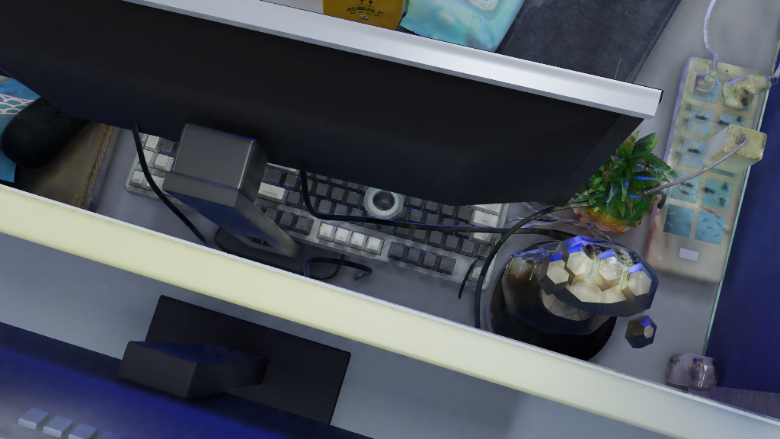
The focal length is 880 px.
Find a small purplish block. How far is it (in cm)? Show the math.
Position in the image: (690, 370)
Edges: (689, 387), (695, 355)
Size in pixels = √((695 − 689)² + (387 − 355)²) = 33 px
True size ≈ 3.6 cm
Depth = focal length × true size / size in pixels = 880 × 3.6 / 33 = 96.0 cm
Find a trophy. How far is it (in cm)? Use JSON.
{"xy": [558, 284], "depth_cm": 77.8}
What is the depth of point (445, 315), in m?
1.042
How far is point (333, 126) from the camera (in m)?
0.653
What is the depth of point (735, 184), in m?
1.027
